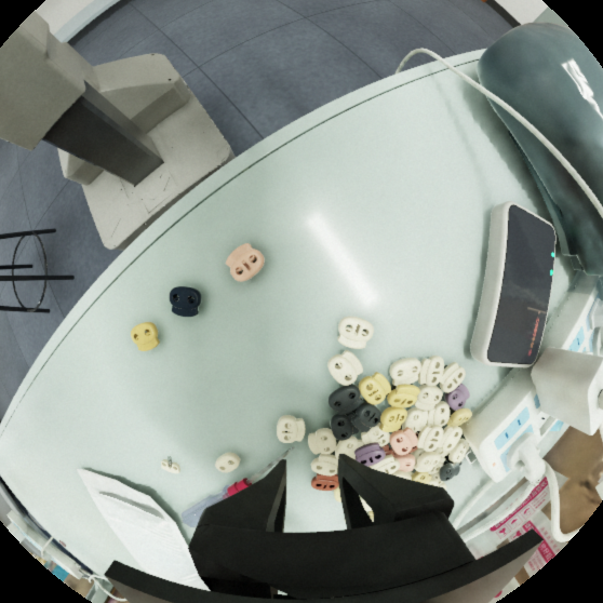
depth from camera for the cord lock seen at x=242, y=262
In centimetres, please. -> About 13.6 cm.
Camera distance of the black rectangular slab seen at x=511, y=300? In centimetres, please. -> About 12.4 cm.
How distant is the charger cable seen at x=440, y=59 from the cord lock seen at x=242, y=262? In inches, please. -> About 7.8 in.
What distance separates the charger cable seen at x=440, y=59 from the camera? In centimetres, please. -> About 10.6 cm.
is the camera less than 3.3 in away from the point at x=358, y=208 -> No.
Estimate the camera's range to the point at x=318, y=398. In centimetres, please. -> About 14.8 cm.
